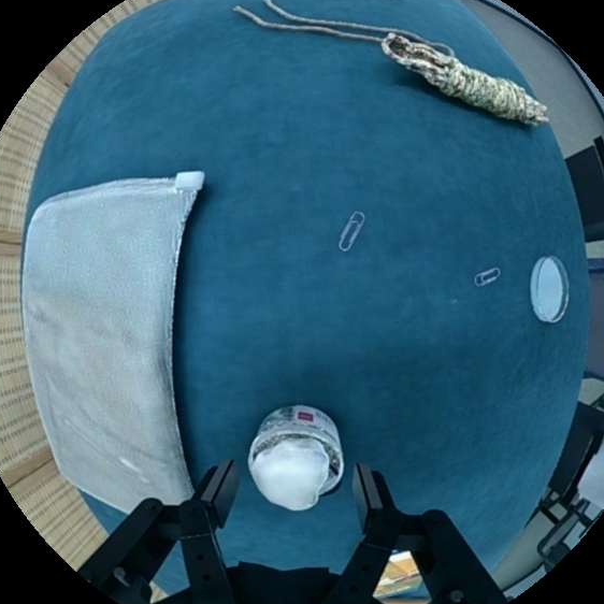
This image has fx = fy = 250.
How far back from the lens is the cloth at (x=87, y=378)?
12.8 centimeters

Checking: how far is the clear round lid at (x=547, y=283) from the cloth at (x=87, y=378)?
39.2 centimeters

From the camera, how far is the clear round lid at (x=547, y=283)?
14.5 centimeters

Work out how far the point at (x=138, y=324) is from the round tub at (x=287, y=422).
11.3 centimeters

Estimate the camera's range to the round tub at (x=287, y=422).
13.3 centimeters

Estimate, in the real 3D scene, the distance from the point at (x=348, y=303) to the point at (x=404, y=431).
10.7 centimeters

